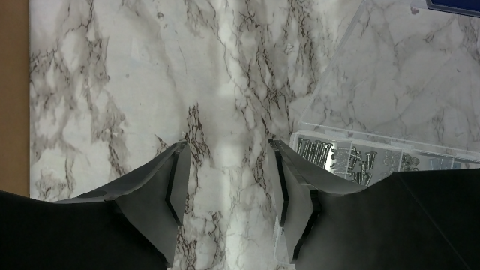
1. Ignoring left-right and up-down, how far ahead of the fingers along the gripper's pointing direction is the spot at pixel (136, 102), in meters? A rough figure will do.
0.12 m.
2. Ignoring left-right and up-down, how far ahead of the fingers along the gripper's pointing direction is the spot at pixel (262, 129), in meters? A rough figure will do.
0.09 m.
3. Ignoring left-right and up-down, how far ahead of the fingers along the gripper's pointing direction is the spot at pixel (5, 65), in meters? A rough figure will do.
0.13 m.
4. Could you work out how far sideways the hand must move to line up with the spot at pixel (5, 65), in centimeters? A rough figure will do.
Left: 22 cm.
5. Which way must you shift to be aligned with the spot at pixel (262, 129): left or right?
Right.
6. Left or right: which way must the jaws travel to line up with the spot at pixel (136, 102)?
Left.
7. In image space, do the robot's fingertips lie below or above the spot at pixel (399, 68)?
Below.
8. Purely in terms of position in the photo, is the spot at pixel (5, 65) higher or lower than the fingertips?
Higher.
